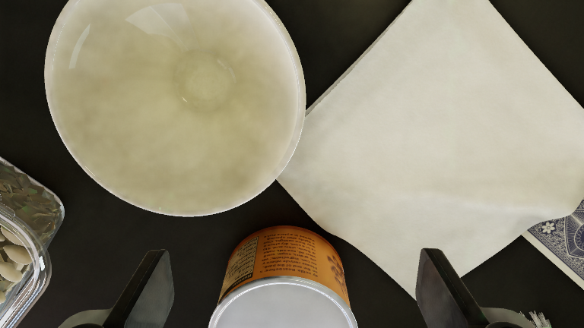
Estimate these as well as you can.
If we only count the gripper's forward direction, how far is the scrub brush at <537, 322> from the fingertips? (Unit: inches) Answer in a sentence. The approach-axis offset between the TCP and the scrub brush at <537, 322> is 3.9 in.
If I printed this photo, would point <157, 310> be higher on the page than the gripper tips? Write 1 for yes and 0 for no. 0.
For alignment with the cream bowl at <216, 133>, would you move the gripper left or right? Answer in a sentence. The side of the gripper that the cream bowl at <216, 133> is on is the left.
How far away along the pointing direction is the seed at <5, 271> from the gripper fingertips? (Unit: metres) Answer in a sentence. The forward distance from the fingertips along the gripper's axis to the seed at <5, 271> is 0.058 m.
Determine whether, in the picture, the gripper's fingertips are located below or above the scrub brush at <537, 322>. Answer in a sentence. The gripper's fingertips appear above the scrub brush at <537, 322> in the picture.
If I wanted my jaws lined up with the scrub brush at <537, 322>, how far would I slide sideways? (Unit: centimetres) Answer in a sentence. Compared with the fingertips, the scrub brush at <537, 322> sits off to the side by 17.8 cm right.
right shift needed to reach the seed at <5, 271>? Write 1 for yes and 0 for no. 0
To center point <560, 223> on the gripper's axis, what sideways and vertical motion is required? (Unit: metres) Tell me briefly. Go 0.181 m right and 0.046 m down.
